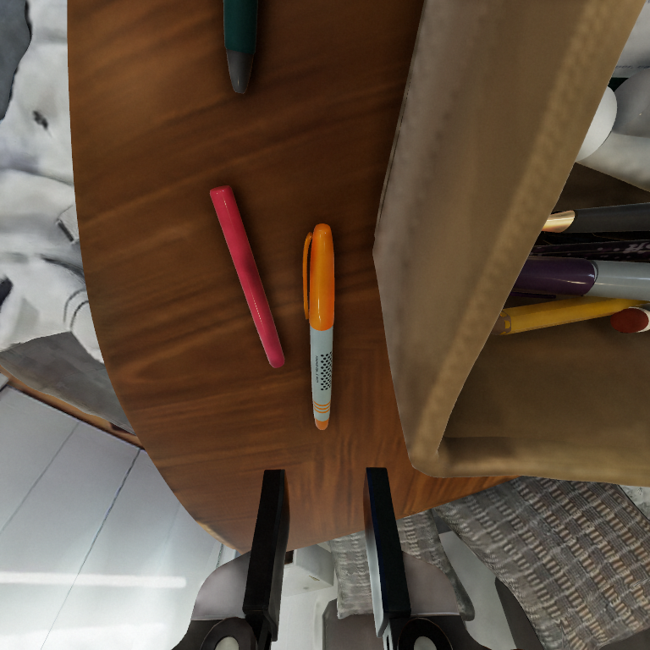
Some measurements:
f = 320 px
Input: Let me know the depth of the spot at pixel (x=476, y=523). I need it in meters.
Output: Approximately 0.97 meters
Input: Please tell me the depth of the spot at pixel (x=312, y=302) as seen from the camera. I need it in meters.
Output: Approximately 0.15 meters
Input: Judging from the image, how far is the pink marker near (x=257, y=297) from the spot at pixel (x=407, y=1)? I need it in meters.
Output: Approximately 0.12 meters
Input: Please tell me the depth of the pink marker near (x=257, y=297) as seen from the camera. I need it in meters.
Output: Approximately 0.15 meters
